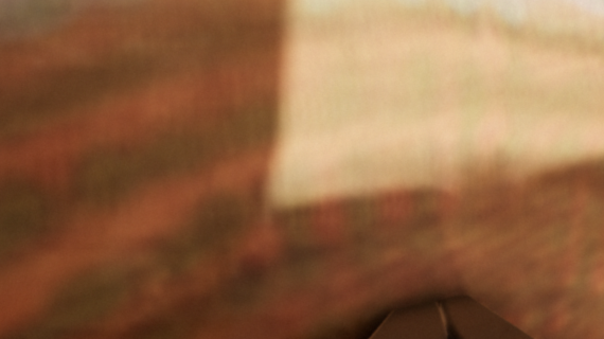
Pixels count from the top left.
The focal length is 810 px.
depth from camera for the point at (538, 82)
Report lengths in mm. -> The point at (538, 82) sits about 102 millimetres away.
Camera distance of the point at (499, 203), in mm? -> Estimated at 102 millimetres.
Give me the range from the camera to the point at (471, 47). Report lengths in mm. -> Depth: 95 millimetres.
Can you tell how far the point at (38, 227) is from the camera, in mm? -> Maybe 73 millimetres.
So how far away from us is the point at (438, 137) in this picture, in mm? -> That's 94 millimetres.
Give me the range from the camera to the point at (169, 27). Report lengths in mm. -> 76 millimetres, roughly.
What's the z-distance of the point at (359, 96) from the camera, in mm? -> 88 millimetres.
